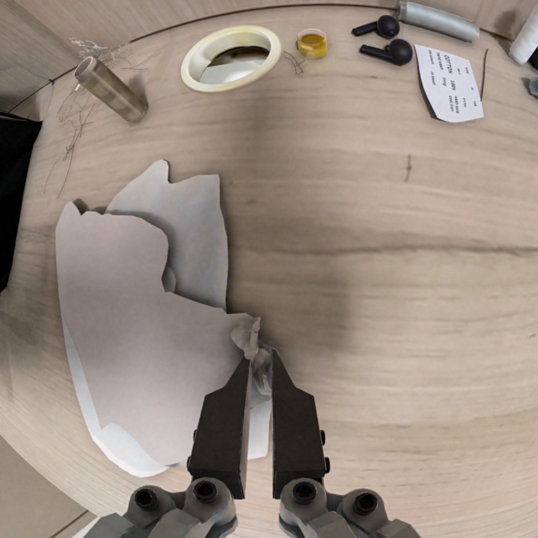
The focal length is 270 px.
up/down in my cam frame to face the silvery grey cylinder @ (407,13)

To line up on the silvery grey cylinder @ (407,13), the camera view shows the gripper should go up.

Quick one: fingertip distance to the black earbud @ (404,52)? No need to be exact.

From the end effector fingertips to the black earbud @ (404,52) it is 0.18 meters.

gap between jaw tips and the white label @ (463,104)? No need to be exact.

Measured from the fingertips, the white label @ (463,104) is 0.18 meters away.

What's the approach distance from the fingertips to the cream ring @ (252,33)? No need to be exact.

For the fingertips to be even with the cream ring @ (252,33), the arm must advance 0.11 meters.

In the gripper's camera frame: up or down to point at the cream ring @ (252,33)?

Aiming the end effector at the cream ring @ (252,33) requires, in the camera image, a move up.

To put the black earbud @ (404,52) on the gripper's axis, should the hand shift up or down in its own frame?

To aim directly at the black earbud @ (404,52), the end effector must shift, in its own frame, up.

